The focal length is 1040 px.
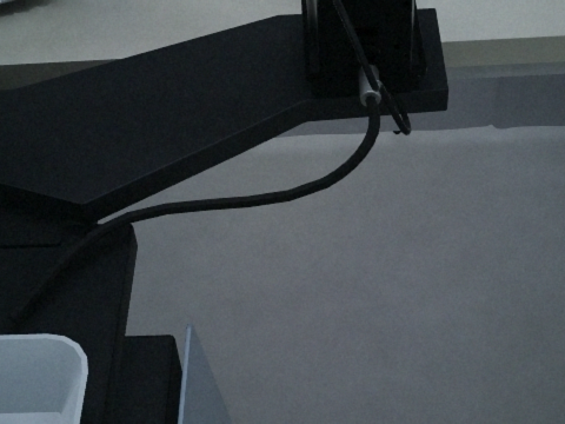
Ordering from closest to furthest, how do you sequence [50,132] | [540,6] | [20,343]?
[20,343], [50,132], [540,6]

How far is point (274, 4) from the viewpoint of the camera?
32.51 inches

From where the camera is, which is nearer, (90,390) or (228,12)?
(90,390)

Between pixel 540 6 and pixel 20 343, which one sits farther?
pixel 540 6

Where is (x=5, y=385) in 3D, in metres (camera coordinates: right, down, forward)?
(-0.146, 0.091, 0.548)

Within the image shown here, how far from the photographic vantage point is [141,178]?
649mm

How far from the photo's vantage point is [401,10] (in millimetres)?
639

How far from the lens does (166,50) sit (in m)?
0.739

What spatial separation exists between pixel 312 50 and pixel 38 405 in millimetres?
296

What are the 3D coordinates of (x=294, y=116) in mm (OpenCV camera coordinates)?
(8, -64, 694)

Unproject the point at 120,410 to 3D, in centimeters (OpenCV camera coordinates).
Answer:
(-8.9, 11.0, 57.6)

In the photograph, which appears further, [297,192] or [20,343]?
[297,192]

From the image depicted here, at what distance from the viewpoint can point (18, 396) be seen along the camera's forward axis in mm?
550

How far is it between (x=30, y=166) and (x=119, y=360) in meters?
0.147

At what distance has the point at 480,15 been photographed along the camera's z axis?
79.4cm

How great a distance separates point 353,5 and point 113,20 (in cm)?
26.3

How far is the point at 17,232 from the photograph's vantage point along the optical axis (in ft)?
2.125

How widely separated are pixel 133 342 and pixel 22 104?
19.9 centimetres

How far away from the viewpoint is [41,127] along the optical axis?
68.7 cm

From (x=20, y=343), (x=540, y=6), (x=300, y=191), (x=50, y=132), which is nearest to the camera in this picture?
(x=20, y=343)

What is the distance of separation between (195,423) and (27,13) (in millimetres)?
408

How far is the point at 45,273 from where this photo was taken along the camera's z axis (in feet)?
2.004
